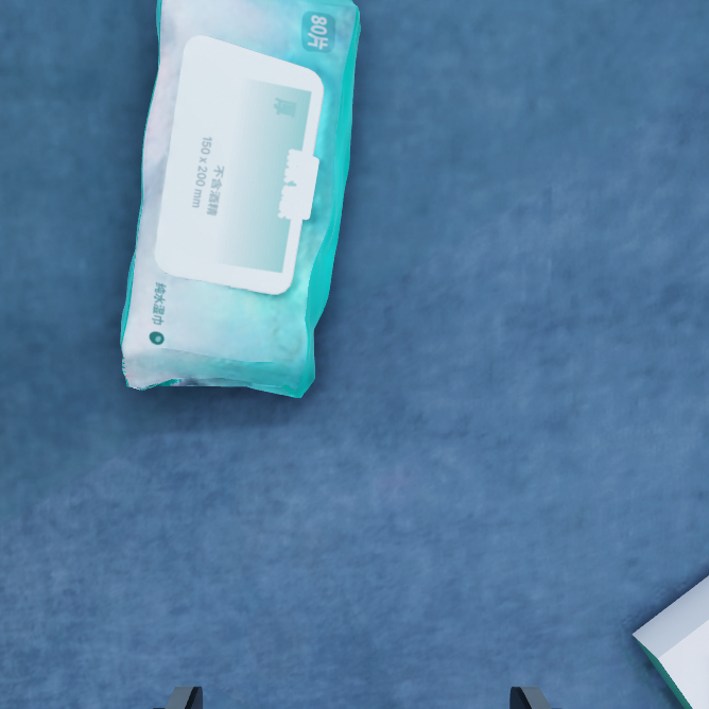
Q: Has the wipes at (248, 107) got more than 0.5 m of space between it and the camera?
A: no
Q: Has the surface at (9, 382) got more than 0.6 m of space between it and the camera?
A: no
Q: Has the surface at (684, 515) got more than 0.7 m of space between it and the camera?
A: no
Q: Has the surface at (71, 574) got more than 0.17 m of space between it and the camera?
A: yes
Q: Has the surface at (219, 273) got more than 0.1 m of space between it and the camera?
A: yes
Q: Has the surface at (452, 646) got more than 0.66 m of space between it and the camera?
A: no
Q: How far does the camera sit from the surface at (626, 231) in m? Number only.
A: 0.324
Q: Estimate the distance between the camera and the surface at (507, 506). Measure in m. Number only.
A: 0.330
